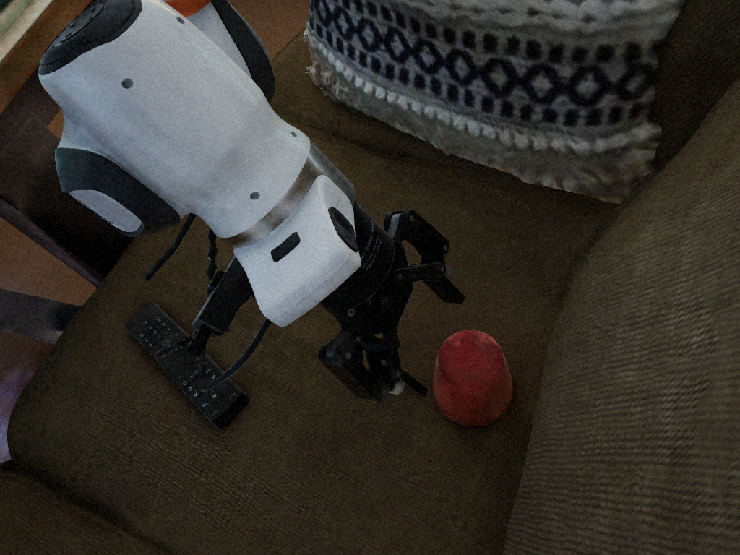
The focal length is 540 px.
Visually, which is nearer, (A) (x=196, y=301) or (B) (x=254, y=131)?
(B) (x=254, y=131)

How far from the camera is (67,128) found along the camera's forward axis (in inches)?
12.86

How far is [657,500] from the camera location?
0.232 meters

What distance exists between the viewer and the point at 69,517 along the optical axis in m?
0.565

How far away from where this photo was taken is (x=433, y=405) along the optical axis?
534mm

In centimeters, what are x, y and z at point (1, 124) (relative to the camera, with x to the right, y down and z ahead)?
(-39.7, -16.5, 57.8)

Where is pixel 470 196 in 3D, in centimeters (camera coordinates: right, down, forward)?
(12.2, -9.8, 65.5)

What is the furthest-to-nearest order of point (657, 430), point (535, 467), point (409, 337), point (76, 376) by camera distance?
1. point (76, 376)
2. point (409, 337)
3. point (535, 467)
4. point (657, 430)

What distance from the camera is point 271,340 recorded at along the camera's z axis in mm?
597

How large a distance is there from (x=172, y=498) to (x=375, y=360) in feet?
0.923

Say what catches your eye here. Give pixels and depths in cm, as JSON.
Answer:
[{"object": "red cup", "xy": [462, 384], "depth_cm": 45.4}]

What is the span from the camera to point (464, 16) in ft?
1.676

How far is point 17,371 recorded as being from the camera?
1.290 m

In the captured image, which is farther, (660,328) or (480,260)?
(480,260)

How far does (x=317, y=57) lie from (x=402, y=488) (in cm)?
54.8

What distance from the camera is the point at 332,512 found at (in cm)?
49.8

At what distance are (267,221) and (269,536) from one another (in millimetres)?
335

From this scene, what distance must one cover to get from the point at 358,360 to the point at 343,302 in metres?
0.047
